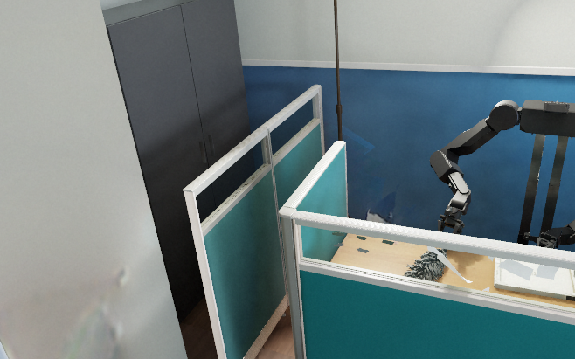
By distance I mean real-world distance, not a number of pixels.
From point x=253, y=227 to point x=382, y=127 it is 1.2 metres.
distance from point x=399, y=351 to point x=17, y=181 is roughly 1.4 metres
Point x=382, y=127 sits 3.1 metres from the camera.
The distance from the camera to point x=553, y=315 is 1.5 metres.
